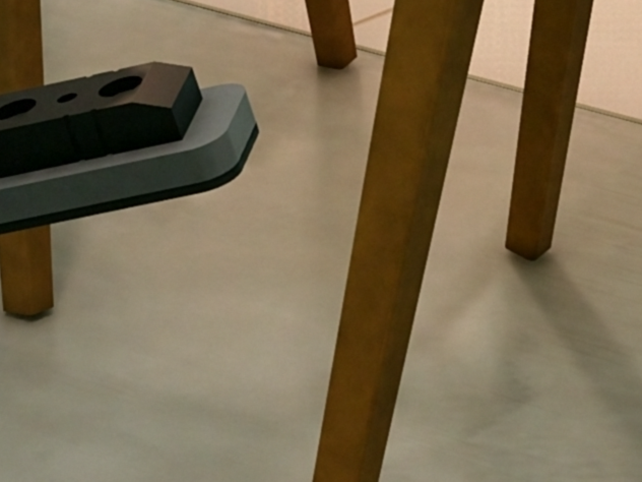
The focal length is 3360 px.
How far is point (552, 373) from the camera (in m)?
1.49
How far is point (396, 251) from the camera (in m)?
1.21
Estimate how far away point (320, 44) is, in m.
1.86
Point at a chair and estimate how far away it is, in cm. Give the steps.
Position in the image: (397, 154)
Edge pixels: (363, 179), (441, 196)
Size in pixels = sqrt((441 - 363)**2 + (196 - 179)**2) = 80 px
True size ~ 3.0 cm
Distance from the camera = focal length * true size / size in pixels = 3360 * 3.0 / 80 = 126.0 cm
